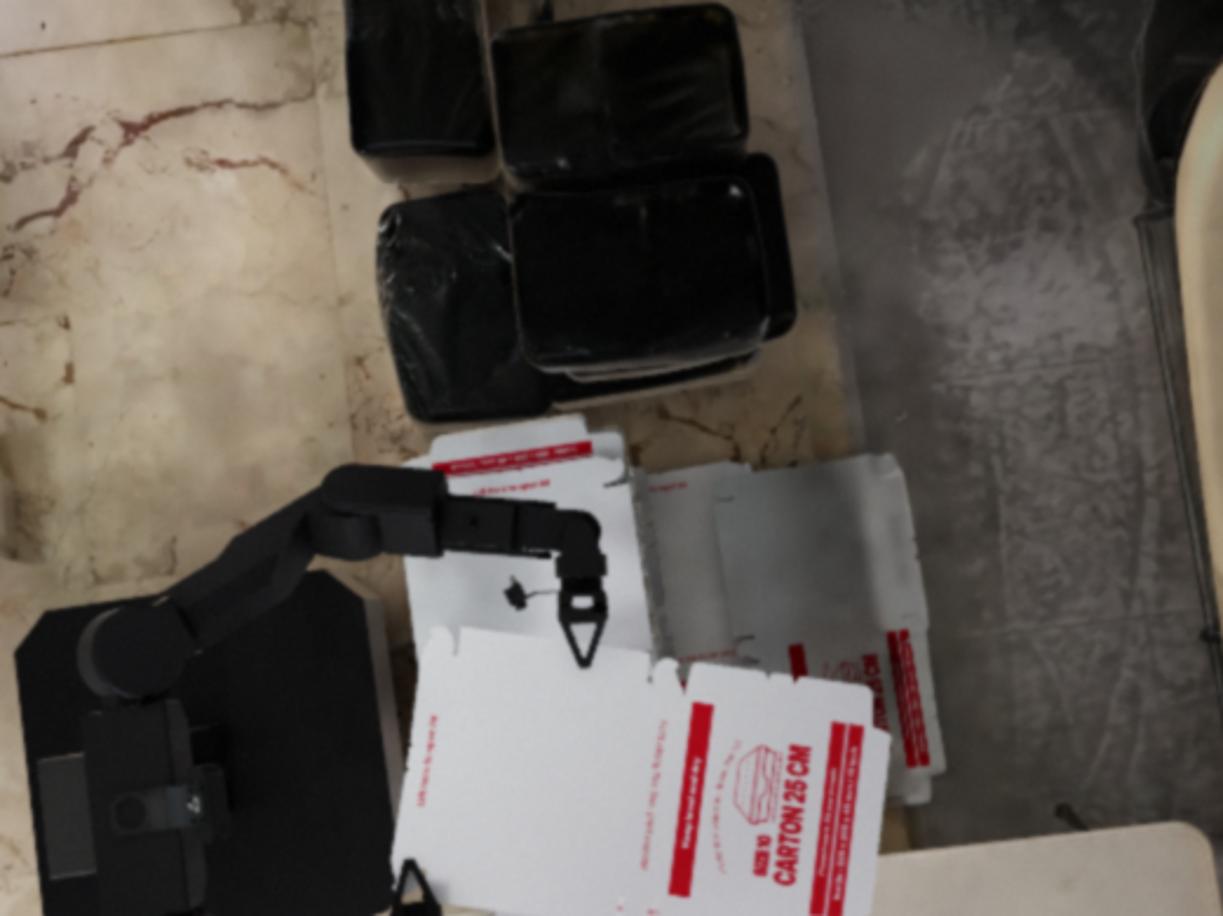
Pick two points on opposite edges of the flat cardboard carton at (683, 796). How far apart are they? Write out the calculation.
True size ≈ 63.5 cm
Endpoints: (408, 758), (879, 824)
Size in the image = √((879 - 408)² + (824 - 758)²) = 476 px
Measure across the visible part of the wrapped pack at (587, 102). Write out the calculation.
True size ≈ 38.8 cm
Endpoints: (495, 113), (746, 85)
Size in the image = √((746 - 495)² + (113 - 85)²) = 253 px
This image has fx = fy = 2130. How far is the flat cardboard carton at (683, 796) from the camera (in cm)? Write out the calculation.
Depth = focal length · true size / size in the image = 2130 · 63.5 / 476 = 284.1 cm
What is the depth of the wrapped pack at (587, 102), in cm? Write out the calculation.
Depth = focal length · true size / size in the image = 2130 · 38.8 / 253 = 326.7 cm
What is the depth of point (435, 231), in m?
3.695
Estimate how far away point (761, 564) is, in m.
3.806
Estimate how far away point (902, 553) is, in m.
3.793
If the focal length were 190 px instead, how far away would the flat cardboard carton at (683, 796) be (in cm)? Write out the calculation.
Depth = focal length · true size / size in the image = 190 · 63.5 / 476 = 25.3 cm
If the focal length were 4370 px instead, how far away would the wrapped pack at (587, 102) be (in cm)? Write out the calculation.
Depth = focal length · true size / size in the image = 4370 · 38.8 / 253 = 670.2 cm
